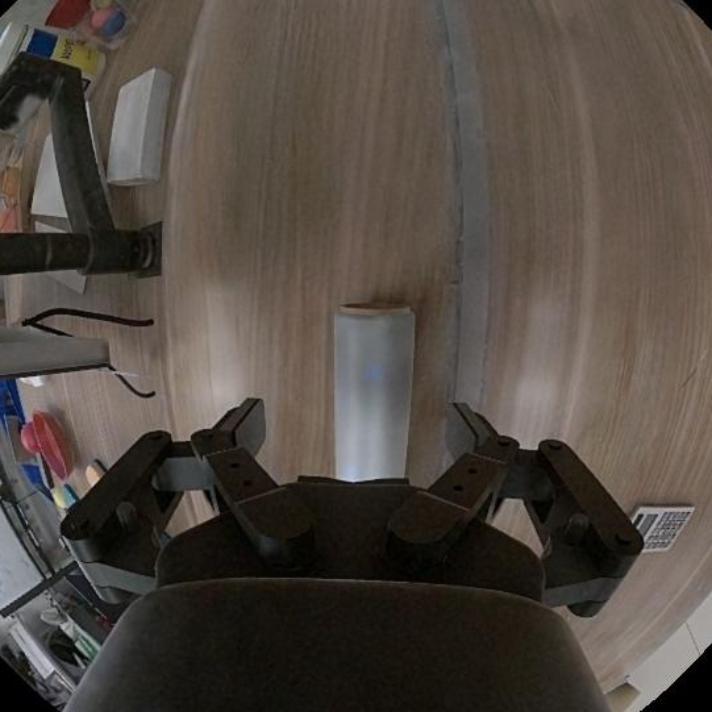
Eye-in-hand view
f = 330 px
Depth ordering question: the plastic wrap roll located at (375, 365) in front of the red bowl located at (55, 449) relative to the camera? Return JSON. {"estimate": true}
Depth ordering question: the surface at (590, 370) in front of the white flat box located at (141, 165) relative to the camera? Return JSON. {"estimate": true}
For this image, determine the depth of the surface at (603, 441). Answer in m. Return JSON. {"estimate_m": 0.189}
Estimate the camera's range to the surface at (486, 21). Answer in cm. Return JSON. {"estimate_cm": 13.5}
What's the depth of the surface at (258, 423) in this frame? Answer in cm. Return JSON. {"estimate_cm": 13.8}
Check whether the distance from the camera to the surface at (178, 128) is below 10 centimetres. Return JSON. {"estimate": false}
